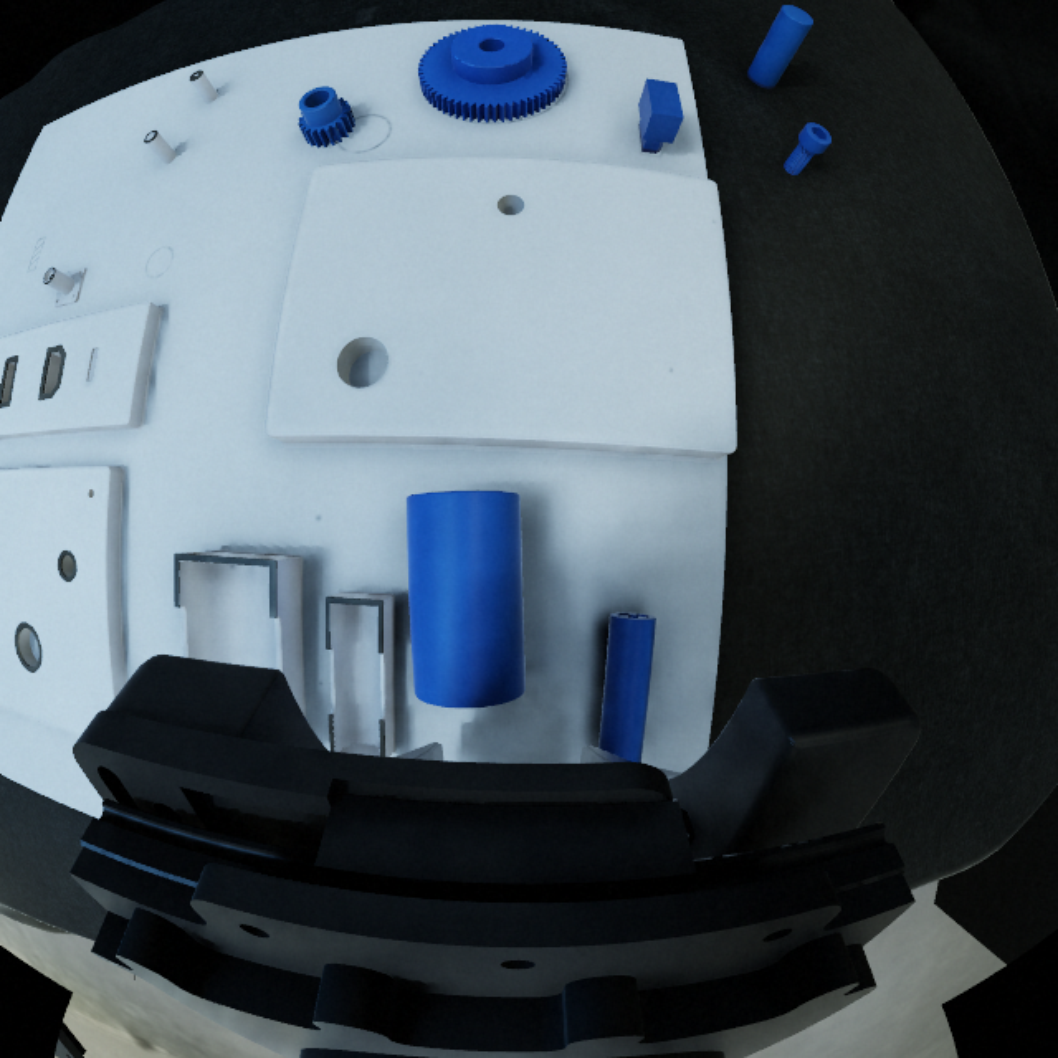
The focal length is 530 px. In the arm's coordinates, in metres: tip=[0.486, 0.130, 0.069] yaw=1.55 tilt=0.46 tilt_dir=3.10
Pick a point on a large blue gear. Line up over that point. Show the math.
Large blue gear: at (491, 80)
Spot straight below the gripper: (511, 740)
Offset right in the image ≈ -0.014 m
Offset up in the image ≈ 0.248 m
Image right, in the arm's axes = (cos(yaw), sin(yaw)) = (cos(1.55), sin(1.55)) = (0.021, 1.000)
Image up, in the arm's axes = (-sin(yaw), cos(yaw)) = (-1.000, 0.021)
Move = offset right × image right + offset up × image up = -0.014 × (0.021, 1.000) + 0.248 × (-1.000, 0.021) = (-0.248, -0.009) m
Goal = tip + move = (0.486, 0.130) + (-0.248, -0.009) = (0.238, 0.121) m
Distance to move = √((-0.248)² + (-0.009)²) = 0.248 m
Lined up already (within 0.02 m)? 0.248 ≥ 0.02, so no
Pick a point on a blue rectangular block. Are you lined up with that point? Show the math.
Blue rectangular block: at (665, 100)
Spot straight below the gripper: (511, 740)
Offset right in the image ≈ 0.050 m
Offset up in the image ≈ 0.229 m
Image right, in the arm's axes = (cos(yaw), sin(yaw)) = (cos(1.55), sin(1.55)) = (0.021, 1.000)
Image up, in the arm's axes = (-sin(yaw), cos(yaw)) = (-1.000, 0.021)
Move = offset right × image right + offset up × image up = 0.050 × (0.021, 1.000) + 0.229 × (-1.000, 0.021) = (-0.228, 0.055) m
Goal = tip + move = (0.486, 0.130) + (-0.228, 0.055) = (0.258, 0.185) m
Distance to move = √((-0.228)² + 0.055²) = 0.235 m
Lined up (within 0.02 m)? 0.235 ≥ 0.02, so no
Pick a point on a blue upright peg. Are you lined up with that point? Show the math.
Blue upright peg: at (792, 23)
Spot straight below the gripper: (511, 740)
Offset right in the image ≈ 0.115 m
Offset up in the image ≈ 0.294 m
Image right, in the arm's axes = (cos(yaw), sin(yaw)) = (cos(1.55), sin(1.55)) = (0.021, 1.000)
Image up, in the arm's axes = (-sin(yaw), cos(yaw)) = (-1.000, 0.021)
Move = offset right × image right + offset up × image up = 0.115 × (0.021, 1.000) + 0.294 × (-1.000, 0.021) = (-0.292, 0.121) m
Goal = tip + move = (0.486, 0.130) + (-0.292, 0.121) = (0.194, 0.251) m
Distance to move = √((-0.292)² + 0.121²) = 0.316 m
Lined up (within 0.02 m)? 0.316 ≥ 0.02, so no
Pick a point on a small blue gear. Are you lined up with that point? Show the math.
Small blue gear: at (321, 108)
Spot straight below the gripper: (511, 740)
Offset right in the image ≈ -0.079 m
Offset up in the image ≈ 0.229 m
Image right, in the arm's axes = (cos(yaw), sin(yaw)) = (cos(1.55), sin(1.55)) = (0.021, 1.000)
Image up, in the arm's axes = (-sin(yaw), cos(yaw)) = (-1.000, 0.021)
Move = offset right × image right + offset up × image up = -0.079 × (0.021, 1.000) + 0.229 × (-1.000, 0.021) = (-0.231, -0.074) m
Goal = tip + move = (0.486, 0.130) + (-0.231, -0.074) = (0.255, 0.056) m
Distance to move = √((-0.231)² + (-0.074)²) = 0.243 m
Lined up (within 0.02 m)? 0.243 ≥ 0.02, so no
